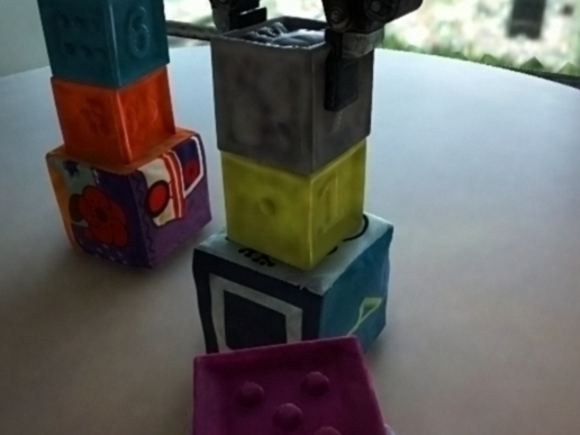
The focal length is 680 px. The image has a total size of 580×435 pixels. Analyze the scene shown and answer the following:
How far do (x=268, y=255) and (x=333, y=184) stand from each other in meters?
0.05

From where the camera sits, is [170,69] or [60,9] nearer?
[60,9]

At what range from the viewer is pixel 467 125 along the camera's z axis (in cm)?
68.5

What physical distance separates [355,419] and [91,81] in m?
0.31

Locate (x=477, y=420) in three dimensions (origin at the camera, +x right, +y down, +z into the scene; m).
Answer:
(0.099, 0.107, 0.361)

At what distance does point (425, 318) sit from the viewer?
0.43 m

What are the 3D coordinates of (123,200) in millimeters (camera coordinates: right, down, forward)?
(-109, -11, 452)

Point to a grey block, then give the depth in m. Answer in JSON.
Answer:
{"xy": [283, 106], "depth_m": 0.298}

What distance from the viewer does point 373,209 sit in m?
0.55

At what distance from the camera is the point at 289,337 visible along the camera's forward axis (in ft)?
1.15

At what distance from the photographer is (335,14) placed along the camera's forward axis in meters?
0.28

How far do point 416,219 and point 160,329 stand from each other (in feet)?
0.72

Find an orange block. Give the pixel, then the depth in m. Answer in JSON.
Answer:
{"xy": [94, 121], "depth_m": 0.448}

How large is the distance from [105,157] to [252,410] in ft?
0.95

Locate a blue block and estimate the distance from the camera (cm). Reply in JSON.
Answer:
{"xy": [87, 26], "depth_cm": 41.2}

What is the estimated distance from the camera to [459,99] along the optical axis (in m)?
0.74

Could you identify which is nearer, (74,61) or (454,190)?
(74,61)

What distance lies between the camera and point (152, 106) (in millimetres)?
460

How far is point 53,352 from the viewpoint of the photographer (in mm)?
415

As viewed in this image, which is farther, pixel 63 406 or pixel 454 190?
pixel 454 190
